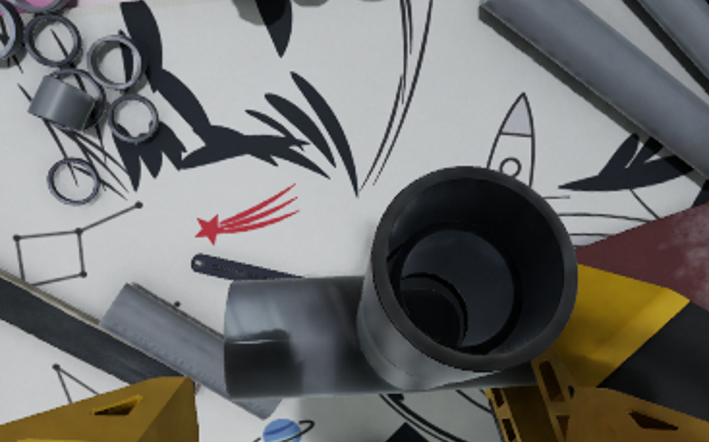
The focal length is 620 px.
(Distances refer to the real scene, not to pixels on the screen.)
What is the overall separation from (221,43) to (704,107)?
20.9 centimetres

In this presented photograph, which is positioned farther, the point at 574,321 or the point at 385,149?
the point at 385,149

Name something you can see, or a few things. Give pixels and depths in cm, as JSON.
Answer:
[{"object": "long grey pipe", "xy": [567, 27], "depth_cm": 24.0}]

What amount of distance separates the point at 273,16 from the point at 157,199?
0.321 ft

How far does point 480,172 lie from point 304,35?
0.17m

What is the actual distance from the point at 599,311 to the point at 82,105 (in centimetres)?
20.5

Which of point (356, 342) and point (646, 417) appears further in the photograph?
point (356, 342)

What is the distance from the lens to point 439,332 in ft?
0.64

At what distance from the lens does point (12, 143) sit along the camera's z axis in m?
0.27

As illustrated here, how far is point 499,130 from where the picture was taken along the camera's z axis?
0.28m

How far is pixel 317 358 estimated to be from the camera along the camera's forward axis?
167 millimetres

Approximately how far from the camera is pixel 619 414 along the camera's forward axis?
81mm

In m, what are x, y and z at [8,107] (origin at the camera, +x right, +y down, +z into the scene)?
(-0.148, -0.049, 0.262)

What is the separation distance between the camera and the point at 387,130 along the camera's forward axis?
277 mm

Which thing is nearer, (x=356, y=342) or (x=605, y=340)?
(x=605, y=340)

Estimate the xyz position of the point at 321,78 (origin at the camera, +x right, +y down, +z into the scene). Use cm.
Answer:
(-1.4, -6.3, 26.6)

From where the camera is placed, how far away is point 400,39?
26.2 cm

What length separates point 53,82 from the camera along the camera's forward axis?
9.44 inches
